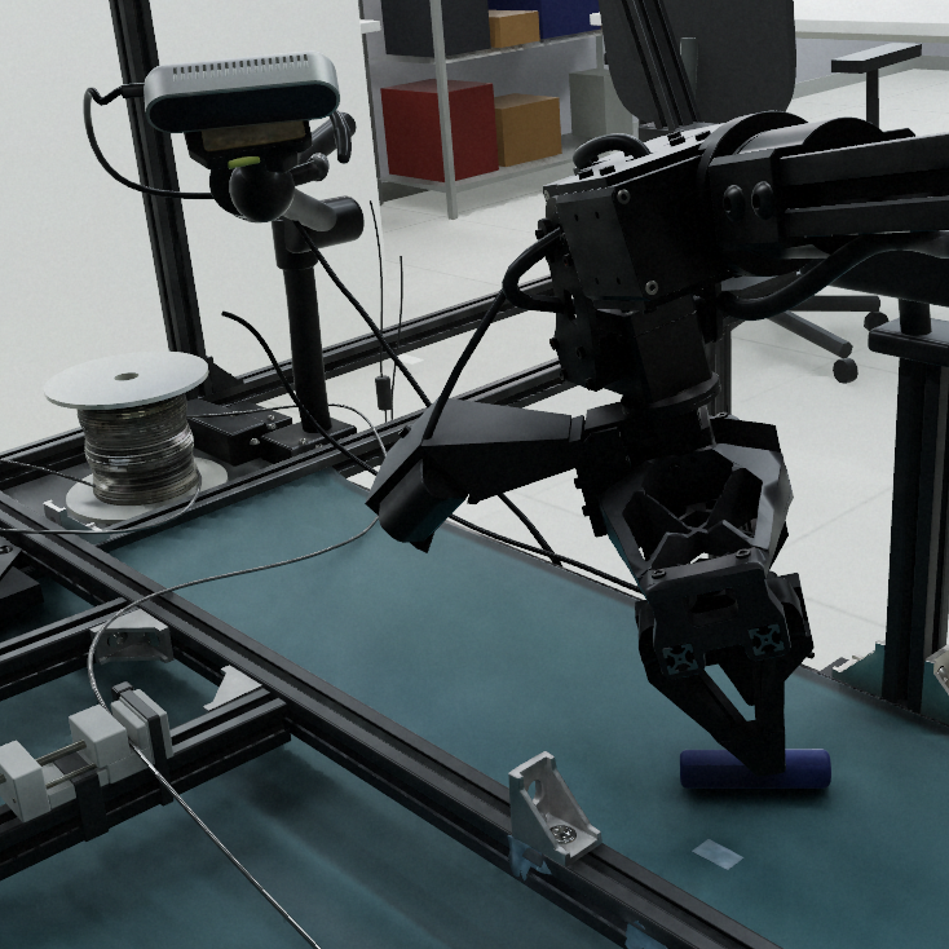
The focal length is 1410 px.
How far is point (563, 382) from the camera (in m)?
1.065
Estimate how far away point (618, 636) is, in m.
0.715
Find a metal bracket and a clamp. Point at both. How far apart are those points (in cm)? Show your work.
Metal bracket: at (563, 838), depth ≈ 50.2 cm
Clamp: at (89, 769), depth ≈ 55.2 cm
Gap in the image plane ≈ 18.3 cm
Depth gap = 55.2 − 50.2 = 5.0 cm
Straight-line distance = √(gap in the image plane² + depth gap²) = √(18.3² + 5.0²) = 19.0 cm
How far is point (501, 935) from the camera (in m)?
0.521
